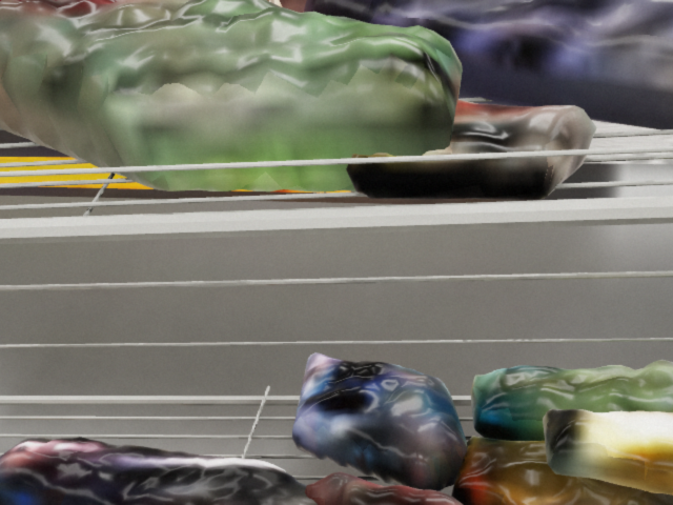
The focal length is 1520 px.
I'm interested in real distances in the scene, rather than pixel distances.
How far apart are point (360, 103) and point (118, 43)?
115mm

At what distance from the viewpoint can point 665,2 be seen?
0.625m

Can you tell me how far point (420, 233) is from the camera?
1963mm

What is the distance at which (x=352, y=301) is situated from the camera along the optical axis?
183.1 cm

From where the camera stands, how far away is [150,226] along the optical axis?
24.31 inches

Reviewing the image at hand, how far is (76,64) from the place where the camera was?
0.649m

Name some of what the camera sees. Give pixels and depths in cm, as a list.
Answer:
- snack packet (387, 416): 84.6 cm
- rack (483, 211): 58.9 cm

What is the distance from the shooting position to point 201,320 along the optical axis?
182.9 cm

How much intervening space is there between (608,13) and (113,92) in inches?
8.24

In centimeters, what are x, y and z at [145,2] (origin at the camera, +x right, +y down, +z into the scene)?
(-8.4, -11.0, 67.3)

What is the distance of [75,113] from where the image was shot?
653 millimetres

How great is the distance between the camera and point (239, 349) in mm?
1763

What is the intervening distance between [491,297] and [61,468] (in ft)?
3.350

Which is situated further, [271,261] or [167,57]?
[271,261]

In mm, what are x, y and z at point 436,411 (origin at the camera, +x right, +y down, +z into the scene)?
(56, 89, 850)

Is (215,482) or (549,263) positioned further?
(549,263)

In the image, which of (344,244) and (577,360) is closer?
(577,360)

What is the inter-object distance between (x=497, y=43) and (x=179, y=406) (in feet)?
3.530
